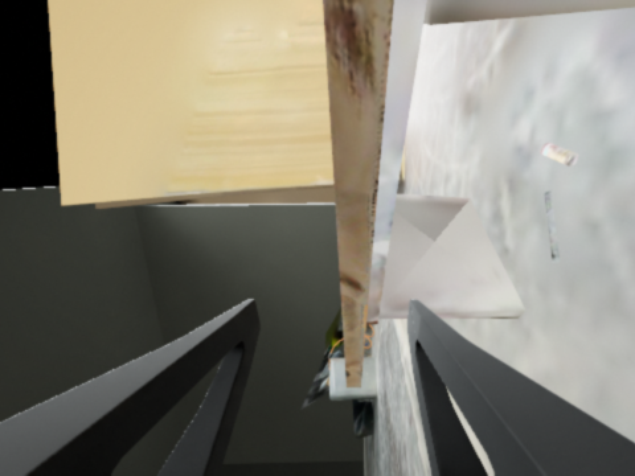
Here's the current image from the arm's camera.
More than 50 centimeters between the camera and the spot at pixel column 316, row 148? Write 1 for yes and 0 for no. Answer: 1
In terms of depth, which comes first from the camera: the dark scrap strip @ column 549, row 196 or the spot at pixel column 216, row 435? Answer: The spot at pixel column 216, row 435
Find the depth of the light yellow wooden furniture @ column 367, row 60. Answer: 7.9 centimeters
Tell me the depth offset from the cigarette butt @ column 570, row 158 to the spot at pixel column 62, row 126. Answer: 89.5 centimeters
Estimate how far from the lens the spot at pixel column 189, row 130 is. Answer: 109.2 centimeters
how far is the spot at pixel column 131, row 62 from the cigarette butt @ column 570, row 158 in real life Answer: 135.5 centimeters
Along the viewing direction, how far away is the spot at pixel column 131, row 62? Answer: 108.6 centimeters
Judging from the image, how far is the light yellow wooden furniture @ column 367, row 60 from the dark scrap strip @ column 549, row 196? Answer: 28.5 centimeters
